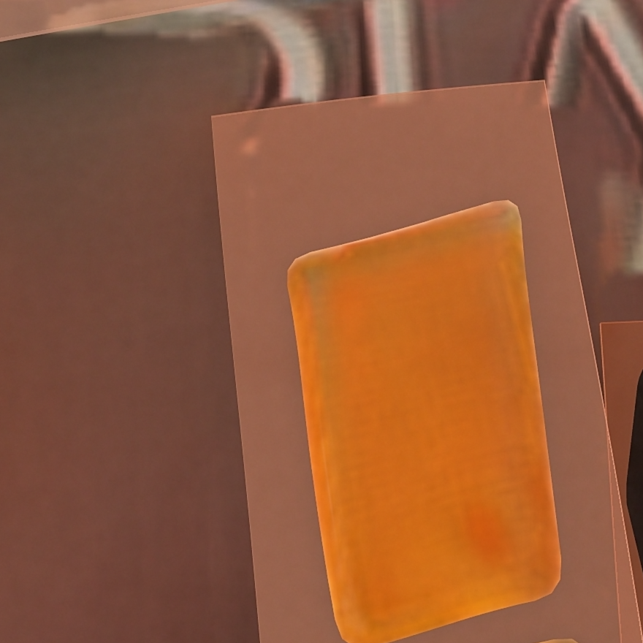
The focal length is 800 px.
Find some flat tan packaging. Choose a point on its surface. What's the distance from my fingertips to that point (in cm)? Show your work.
Where the fingertips would meet: at (299, 433), depth ≈ 7.7 cm
Flat tan packaging: at (397, 543), depth ≈ 11.5 cm
Forward = object depth − fingertip depth = 11.5 − 7.7 = 3.8 cm
Right of the fingertips ≈ 0.9 cm
Down from the fingertips ≈ 2.0 cm
Straight-line distance = √(forward² + right² + down²) = √(3.8² + 0.9² + 2.0²) = 4.4 cm
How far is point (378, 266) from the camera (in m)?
0.128
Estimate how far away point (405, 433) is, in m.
0.120
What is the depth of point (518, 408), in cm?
12.3
